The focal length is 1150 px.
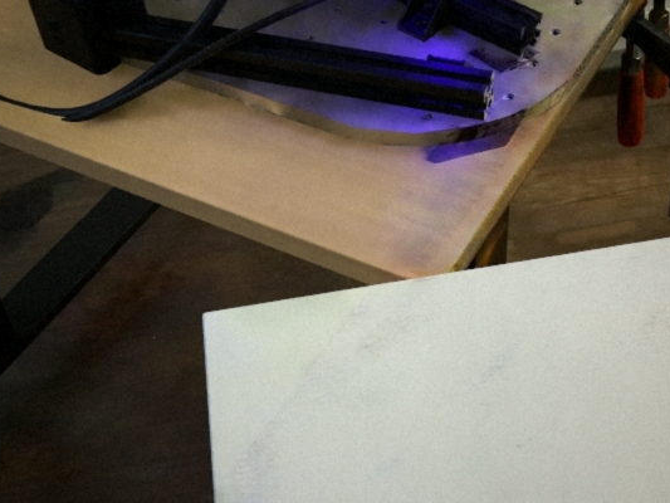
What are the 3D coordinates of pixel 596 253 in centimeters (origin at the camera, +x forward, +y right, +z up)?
(56.5, 12.8, -0.1)

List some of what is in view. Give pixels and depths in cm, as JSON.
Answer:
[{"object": "black cord", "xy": [125, 98], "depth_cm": 81.5}]

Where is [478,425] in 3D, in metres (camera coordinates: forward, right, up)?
(0.503, 0.063, -0.076)

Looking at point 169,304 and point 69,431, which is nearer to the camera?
point 69,431

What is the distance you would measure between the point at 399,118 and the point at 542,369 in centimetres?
30.2

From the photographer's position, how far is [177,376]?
5.579 feet

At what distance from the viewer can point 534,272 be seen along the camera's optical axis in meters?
0.560

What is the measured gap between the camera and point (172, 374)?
1.705 meters

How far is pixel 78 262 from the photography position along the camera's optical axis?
174.1 cm

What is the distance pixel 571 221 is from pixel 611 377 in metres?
1.350

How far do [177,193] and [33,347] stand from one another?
1076 mm

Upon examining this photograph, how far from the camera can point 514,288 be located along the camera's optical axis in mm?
555

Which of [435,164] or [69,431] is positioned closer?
[435,164]

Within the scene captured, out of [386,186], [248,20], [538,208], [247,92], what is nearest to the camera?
[386,186]

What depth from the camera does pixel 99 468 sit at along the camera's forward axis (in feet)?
5.263

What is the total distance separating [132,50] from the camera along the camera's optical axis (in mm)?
843

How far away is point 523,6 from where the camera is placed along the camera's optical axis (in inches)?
32.05

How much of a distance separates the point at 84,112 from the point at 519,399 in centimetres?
44.0
